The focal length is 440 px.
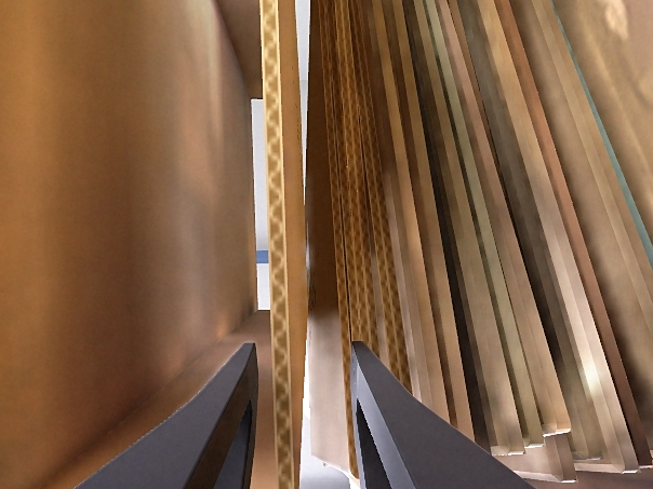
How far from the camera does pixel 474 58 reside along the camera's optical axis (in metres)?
0.263

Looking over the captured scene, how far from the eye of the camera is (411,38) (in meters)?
0.262

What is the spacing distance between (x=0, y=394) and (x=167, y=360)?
12.5 centimetres

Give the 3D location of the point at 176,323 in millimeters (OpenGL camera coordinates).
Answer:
(-85, -45, -245)

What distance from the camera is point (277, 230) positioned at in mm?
98

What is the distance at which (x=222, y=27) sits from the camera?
0.428m

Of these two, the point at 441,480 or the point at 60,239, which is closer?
the point at 441,480

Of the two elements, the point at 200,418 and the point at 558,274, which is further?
the point at 558,274

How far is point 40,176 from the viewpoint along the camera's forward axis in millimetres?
125

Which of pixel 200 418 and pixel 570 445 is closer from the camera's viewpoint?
pixel 200 418

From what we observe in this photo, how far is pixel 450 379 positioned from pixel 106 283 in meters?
0.134

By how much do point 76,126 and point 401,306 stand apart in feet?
0.457

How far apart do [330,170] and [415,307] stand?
0.295 ft

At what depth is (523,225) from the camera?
0.212m

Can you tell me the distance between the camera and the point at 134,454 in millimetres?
62

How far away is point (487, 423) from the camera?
0.166 metres

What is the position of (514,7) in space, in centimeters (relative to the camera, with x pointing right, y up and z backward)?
(11.9, 15.0, -28.6)

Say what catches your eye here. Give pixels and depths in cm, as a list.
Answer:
- flat brown carton [445, 312]: 17.3 cm
